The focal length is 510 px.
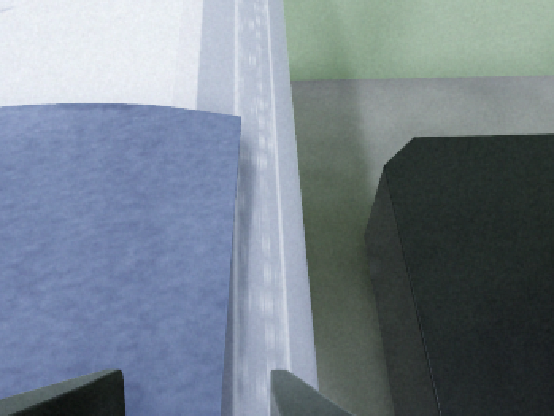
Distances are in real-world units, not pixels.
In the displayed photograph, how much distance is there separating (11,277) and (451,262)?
2.224 feet

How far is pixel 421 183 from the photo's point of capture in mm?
810

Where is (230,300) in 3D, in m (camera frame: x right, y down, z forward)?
(-0.012, 0.025, 0.134)

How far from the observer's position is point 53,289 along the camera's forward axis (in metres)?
0.12

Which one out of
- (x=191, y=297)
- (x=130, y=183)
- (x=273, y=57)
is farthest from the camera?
(x=273, y=57)

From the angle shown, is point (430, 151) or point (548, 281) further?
point (430, 151)

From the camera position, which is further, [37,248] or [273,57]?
[273,57]

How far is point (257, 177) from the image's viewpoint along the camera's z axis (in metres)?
0.16

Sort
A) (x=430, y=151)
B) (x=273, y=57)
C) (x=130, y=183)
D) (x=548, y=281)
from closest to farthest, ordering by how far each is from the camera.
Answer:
(x=130, y=183), (x=273, y=57), (x=548, y=281), (x=430, y=151)

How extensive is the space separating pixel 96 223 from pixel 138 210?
12mm

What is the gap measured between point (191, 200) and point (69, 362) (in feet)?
0.17

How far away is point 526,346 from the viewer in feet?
2.14

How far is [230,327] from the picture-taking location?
0.13 metres

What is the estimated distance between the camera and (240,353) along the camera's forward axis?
127mm

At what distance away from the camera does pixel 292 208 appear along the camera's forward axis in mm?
167

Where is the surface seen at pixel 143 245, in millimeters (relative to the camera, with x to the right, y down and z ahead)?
(-34, 10, 131)

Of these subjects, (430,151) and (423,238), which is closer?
(423,238)

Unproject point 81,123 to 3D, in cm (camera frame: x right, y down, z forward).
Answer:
(-6.0, -2.6, 15.7)

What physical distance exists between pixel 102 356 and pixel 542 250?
75.4cm

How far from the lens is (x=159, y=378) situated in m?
0.11

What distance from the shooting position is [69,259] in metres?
0.13

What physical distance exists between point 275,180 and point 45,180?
2.73 inches

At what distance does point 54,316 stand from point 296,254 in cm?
7.0
